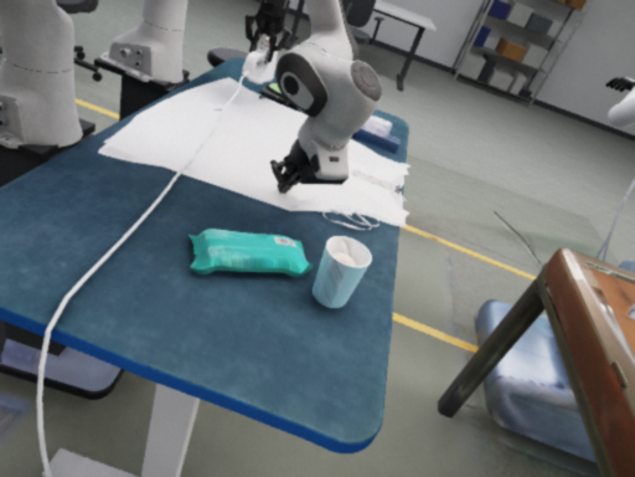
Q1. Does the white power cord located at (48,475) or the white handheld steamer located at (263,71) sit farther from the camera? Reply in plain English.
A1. The white handheld steamer is further.

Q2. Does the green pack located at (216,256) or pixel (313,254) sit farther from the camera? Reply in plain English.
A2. Pixel (313,254) is further.

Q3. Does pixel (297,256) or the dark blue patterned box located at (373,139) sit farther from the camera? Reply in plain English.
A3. The dark blue patterned box located at (373,139) is further.

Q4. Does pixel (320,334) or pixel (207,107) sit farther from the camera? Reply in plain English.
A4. Pixel (207,107) is further.

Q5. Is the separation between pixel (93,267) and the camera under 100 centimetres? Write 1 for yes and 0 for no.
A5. 1

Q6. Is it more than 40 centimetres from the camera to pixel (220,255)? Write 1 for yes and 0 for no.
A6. 1

